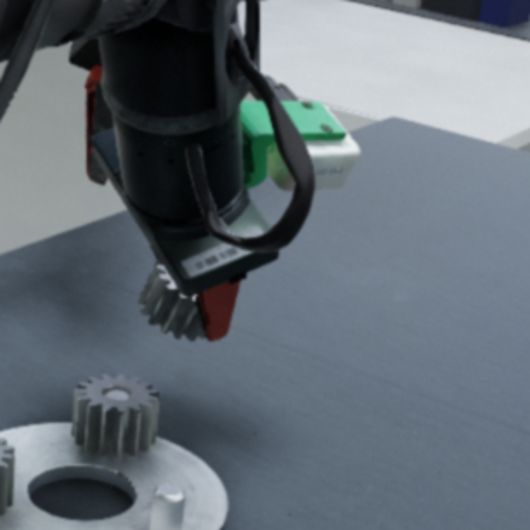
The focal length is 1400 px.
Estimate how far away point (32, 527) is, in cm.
62.2
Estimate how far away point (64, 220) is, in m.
2.001
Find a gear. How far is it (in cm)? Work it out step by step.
Position in the image: (127, 426)
Endpoints: (72, 413), (157, 418)
Size in the image = √((157 - 72)² + (418 - 413)²) = 85 px
Actual size ≈ 4.2 cm
Distance = focal length × actual size / size in the image = 1400 × 4.2 / 85 = 69.2 cm
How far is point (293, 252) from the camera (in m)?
1.010
